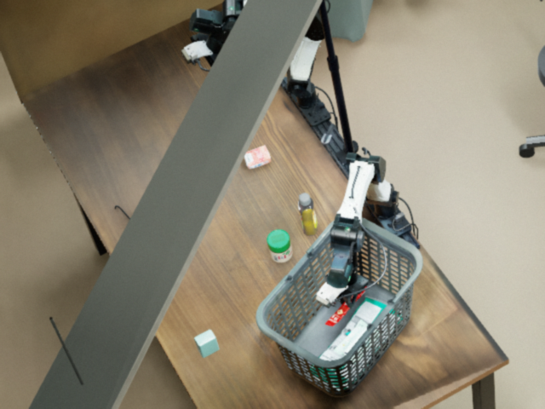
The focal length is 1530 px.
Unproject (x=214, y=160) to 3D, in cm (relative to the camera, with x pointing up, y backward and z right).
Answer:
(6.6, -230.7, -8.8)

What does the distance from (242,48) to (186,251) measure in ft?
1.278

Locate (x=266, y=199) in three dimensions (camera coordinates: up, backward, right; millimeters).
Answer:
(14, -4658, -19)

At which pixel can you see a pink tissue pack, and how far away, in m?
(261, 158), 4.718 m

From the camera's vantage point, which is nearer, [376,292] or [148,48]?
[376,292]

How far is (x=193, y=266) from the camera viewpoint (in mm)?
4551

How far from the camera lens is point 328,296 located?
4.040m

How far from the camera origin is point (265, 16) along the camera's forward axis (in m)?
2.465

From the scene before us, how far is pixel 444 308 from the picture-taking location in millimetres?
4348

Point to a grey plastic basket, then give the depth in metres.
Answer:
(307, 349), 4.300 metres

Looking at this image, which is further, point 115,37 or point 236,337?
point 115,37

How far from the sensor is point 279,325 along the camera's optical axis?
4.203m

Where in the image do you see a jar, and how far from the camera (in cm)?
[278, 259], 449.4 cm

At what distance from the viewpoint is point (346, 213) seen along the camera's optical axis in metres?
4.010

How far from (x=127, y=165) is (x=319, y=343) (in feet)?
3.050

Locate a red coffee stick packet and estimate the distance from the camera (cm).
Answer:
(338, 313), 415.6 cm

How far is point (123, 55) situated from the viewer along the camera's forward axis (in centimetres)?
508.5

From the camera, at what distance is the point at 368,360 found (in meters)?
4.228

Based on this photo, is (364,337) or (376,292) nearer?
(364,337)

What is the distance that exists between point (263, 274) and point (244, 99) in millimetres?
2162

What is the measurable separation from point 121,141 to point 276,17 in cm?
246.2
